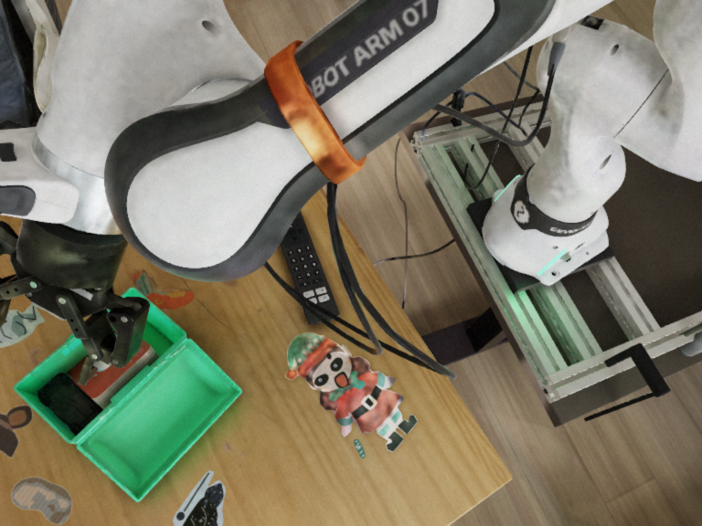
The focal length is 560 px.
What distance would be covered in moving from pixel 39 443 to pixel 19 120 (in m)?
0.451

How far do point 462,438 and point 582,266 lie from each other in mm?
456

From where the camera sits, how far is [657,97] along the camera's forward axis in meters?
0.596

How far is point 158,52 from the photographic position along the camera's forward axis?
0.331 metres

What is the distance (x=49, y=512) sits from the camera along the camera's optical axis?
0.522 m

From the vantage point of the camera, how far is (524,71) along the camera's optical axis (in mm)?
736

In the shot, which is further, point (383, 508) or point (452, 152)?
point (452, 152)

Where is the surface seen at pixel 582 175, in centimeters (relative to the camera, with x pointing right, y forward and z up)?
(29.8, 71.6, 11.2)

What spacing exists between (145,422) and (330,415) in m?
0.189

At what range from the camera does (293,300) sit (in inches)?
25.86

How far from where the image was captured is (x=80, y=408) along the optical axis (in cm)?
53.9

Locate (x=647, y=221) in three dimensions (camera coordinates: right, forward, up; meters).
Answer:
(0.568, 1.067, 0.080)

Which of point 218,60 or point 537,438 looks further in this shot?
point 537,438

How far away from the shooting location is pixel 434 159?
1009 millimetres

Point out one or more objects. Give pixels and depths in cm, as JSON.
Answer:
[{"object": "green storage box", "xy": [186, 407], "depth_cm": 58.0}]

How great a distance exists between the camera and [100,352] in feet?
1.533

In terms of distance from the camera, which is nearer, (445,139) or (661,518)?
(445,139)

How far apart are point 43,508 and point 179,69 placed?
0.433 m
